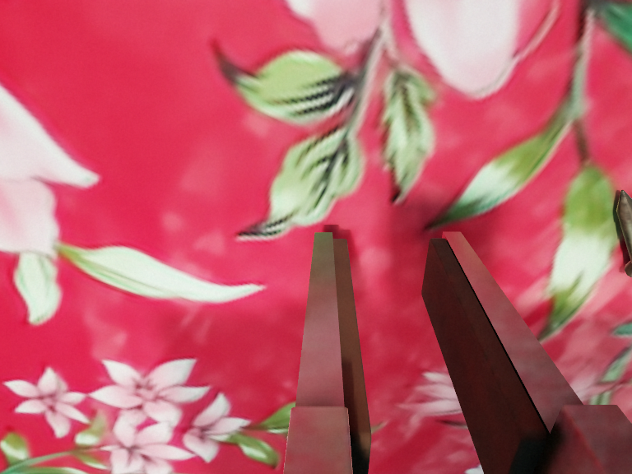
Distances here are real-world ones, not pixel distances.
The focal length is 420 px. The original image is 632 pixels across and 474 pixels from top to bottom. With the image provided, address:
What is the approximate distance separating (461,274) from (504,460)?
0.104ft

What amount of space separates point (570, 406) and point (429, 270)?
0.147 feet

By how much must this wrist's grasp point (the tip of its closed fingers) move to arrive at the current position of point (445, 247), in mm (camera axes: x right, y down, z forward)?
(11, -4, -8)

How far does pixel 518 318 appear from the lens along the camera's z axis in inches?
2.58

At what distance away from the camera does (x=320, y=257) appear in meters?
0.081

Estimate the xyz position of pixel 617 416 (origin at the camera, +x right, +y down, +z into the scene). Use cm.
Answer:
(3.2, 1.9, 4.5)

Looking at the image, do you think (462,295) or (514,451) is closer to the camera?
(514,451)

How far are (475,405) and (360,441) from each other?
24mm

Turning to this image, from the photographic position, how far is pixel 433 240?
0.286 ft

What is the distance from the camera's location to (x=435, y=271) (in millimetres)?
84

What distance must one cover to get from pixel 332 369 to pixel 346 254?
30 mm

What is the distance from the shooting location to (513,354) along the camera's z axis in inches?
2.33

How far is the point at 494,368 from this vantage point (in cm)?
5.8

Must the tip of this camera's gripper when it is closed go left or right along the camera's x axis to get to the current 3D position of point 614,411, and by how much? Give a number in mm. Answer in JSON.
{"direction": "right", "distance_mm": 17}

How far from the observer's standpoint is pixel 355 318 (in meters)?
0.066

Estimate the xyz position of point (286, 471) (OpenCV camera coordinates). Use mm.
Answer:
(-3, 22, 40)

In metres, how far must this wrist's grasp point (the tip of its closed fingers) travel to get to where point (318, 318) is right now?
0.031

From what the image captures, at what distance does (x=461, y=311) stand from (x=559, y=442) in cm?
2.5

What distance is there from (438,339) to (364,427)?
38mm

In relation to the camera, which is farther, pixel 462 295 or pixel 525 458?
pixel 462 295

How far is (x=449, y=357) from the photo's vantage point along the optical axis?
75 mm

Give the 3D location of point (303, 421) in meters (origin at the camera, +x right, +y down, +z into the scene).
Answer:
(-0.001, 0.019, 0.044)

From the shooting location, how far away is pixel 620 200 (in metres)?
0.100
